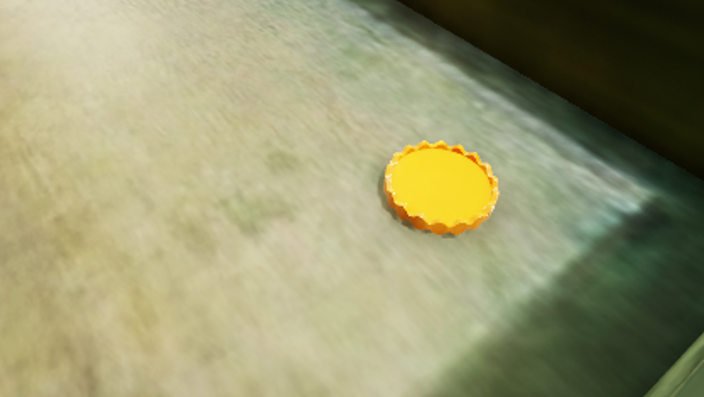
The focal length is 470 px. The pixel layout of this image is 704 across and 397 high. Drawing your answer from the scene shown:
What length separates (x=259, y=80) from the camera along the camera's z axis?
0.572ft

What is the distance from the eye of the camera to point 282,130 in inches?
6.20

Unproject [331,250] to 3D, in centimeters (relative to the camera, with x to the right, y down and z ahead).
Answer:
(-0.6, 1.4, 12.8)

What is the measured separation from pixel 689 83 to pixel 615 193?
3.6 cm

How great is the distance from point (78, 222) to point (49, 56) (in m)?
0.093

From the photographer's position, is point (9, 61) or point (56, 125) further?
point (9, 61)

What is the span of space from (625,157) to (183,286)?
13.8cm

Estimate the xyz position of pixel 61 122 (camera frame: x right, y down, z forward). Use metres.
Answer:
(-0.102, -0.027, 0.155)

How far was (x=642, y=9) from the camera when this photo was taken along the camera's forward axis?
141 millimetres

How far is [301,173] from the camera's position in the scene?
0.478ft

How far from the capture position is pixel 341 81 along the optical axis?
17.6cm

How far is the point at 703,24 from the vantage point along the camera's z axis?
0.132 m

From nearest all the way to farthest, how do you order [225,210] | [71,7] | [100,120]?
[225,210] → [100,120] → [71,7]

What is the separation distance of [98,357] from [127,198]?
48mm

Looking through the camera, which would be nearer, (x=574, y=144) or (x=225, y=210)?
(x=225, y=210)

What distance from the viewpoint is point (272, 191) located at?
14.0 cm

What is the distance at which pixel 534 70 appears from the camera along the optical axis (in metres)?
0.178

